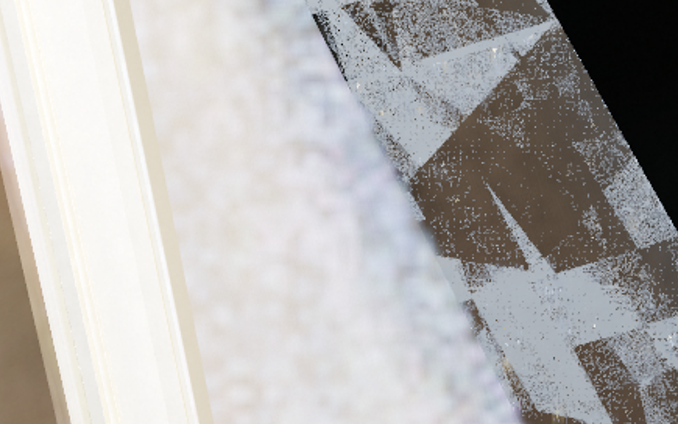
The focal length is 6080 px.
Input: Assess if pixel column 424, row 180 is at a larger distance from the camera than pixel column 8, row 421. Return JSON.
Output: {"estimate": false}
Input: From the camera, how far is pixel column 259, row 290? Measure in centimetres. Return JSON.
Output: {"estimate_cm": 371}
Input: Let me know the depth of pixel column 571, row 392. Measure in centimetres. Return JSON.
Output: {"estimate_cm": 292}
Input: Guess how far pixel column 98, row 153 is from the lens. Measure in centimetres. Return JSON.
Output: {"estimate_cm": 444}
Input: From this vantage point, how far off is pixel column 159, row 133? Measure in centimetres. Return JSON.
Output: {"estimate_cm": 397}
Input: Tell me the distance between the camera and pixel column 170, row 127. Measure in centimetres. Return JSON.
Output: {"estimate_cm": 391}
